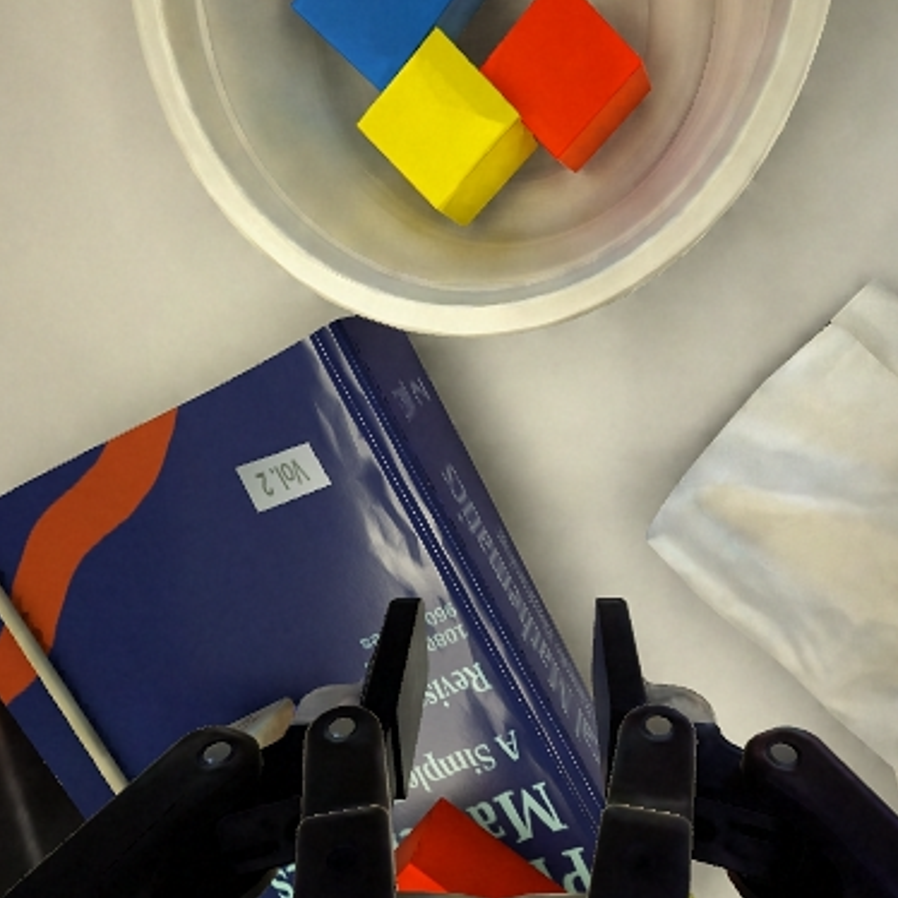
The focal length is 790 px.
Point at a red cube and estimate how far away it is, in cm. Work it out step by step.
Position in the image: (565, 68)
Opposite edges: (516, 22), (619, 125)
Apparent size = sqrt((619 - 516)^2 + (125 - 22)^2) = 146 px
True size: about 3.8 cm
Distance from the camera = focal length * true size / apparent size = 790 * 3.8 / 146 = 20.6 cm
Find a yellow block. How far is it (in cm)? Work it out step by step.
Position in the image: (462, 123)
Opposite edges: (395, 77), (502, 184)
Apparent size = sqrt((502 - 395)^2 + (184 - 77)^2) = 151 px
True size: about 3.8 cm
Distance from the camera = focal length * true size / apparent size = 790 * 3.8 / 151 = 19.9 cm
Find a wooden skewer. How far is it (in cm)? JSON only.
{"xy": [109, 762], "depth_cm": 27.1}
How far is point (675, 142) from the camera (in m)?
0.206
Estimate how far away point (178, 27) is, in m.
0.184
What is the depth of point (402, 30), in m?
0.192
